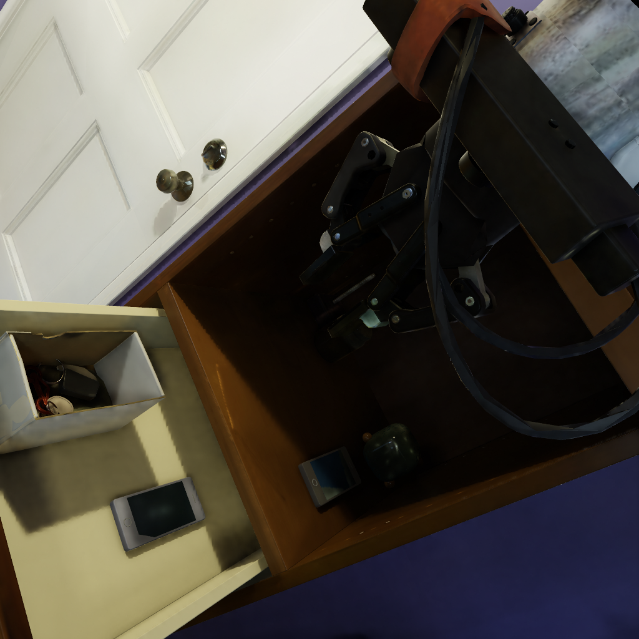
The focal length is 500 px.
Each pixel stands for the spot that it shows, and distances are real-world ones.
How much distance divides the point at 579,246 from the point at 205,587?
482mm

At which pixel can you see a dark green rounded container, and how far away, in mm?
(392,446), 679 mm

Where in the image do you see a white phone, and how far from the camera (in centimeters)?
[141, 527], 51.3 centimeters

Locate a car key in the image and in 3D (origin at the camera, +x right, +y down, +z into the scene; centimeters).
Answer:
(83, 380), at (-25.2, 6.5, 53.4)

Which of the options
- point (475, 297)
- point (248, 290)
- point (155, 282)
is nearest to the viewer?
point (475, 297)

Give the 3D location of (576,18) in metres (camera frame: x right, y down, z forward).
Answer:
(0.109, -0.127, 0.212)

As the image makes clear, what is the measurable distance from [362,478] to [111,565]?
1.083 feet

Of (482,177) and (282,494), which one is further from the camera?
(282,494)

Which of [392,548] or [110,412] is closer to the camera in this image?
[392,548]

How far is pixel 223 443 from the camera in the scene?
1.749ft

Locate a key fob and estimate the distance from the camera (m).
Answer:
(52,405), 0.491 m

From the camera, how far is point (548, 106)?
7.42 inches

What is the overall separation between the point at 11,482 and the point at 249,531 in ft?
0.961

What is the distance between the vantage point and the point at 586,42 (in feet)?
0.687

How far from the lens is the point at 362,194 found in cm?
34.3

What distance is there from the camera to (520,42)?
0.230m

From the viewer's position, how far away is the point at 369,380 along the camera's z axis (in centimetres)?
85.6

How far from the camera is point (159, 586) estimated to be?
50.5cm

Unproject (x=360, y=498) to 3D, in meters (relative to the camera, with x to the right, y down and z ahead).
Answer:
(0.053, 0.234, 0.654)

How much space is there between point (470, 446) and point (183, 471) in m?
0.429

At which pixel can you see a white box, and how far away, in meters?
(143, 391), 0.540 meters

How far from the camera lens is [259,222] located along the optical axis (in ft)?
1.808
